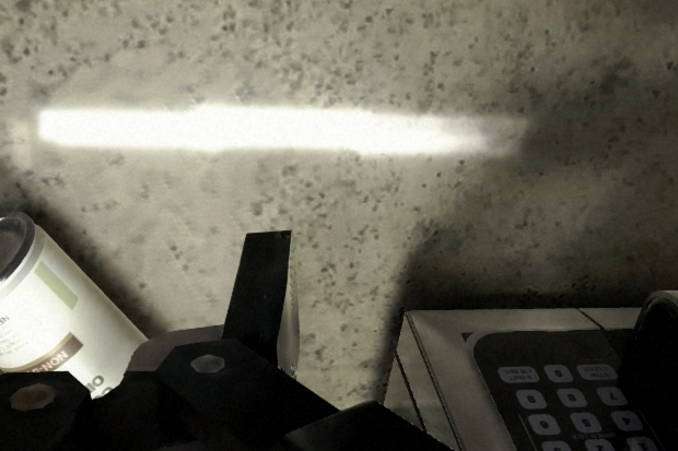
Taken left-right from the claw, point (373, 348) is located 2.5 cm left.
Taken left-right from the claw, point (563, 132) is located 6.2 cm right.
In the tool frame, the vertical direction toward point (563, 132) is down.
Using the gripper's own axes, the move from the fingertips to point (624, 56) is 8.6 cm right, 3.8 cm down and 29.1 cm forward.
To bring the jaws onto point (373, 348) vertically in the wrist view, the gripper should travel 19.4 cm down.
